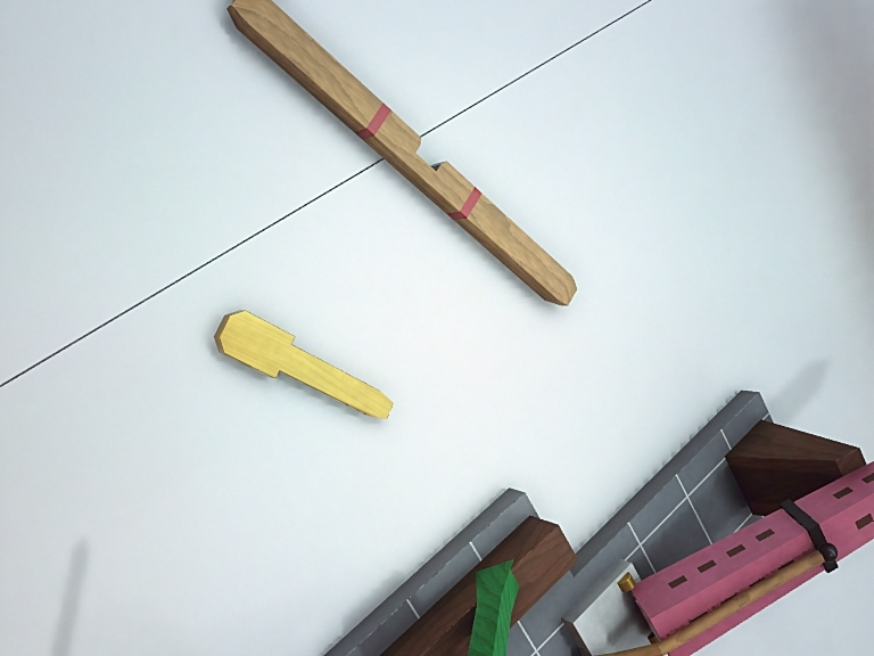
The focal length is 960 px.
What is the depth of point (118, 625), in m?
0.306
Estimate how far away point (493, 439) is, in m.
0.377
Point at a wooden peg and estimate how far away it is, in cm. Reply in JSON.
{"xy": [252, 334], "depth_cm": 31.9}
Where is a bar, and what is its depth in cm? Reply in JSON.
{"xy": [386, 131], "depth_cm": 33.8}
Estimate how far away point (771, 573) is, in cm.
36.9
